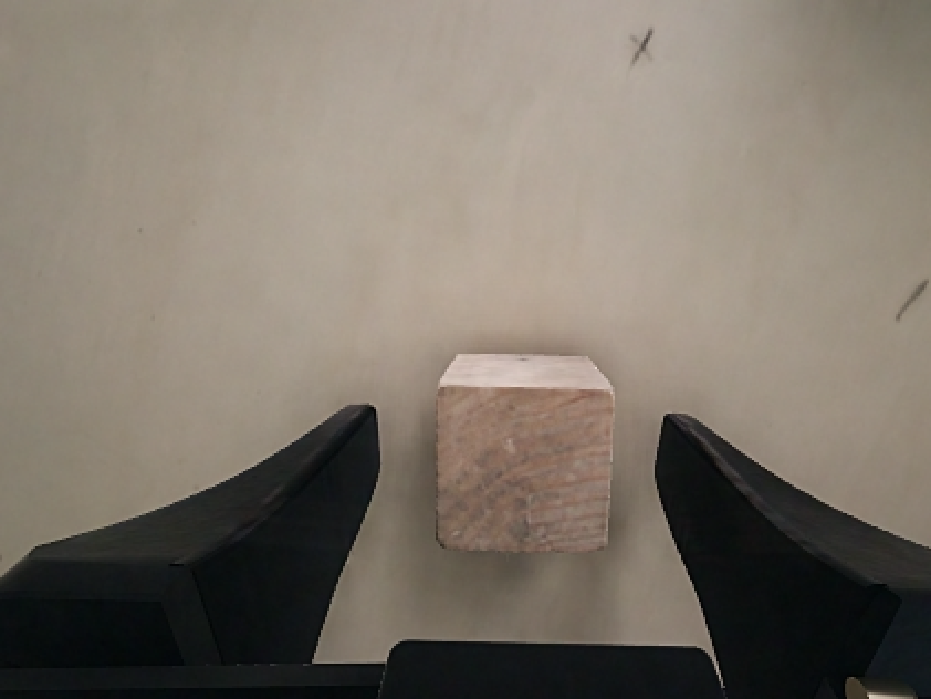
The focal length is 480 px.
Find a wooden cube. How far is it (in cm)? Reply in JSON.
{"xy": [525, 485], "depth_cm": 10.5}
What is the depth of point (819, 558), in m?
0.065
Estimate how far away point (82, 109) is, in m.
0.129
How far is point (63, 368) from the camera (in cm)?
14.1
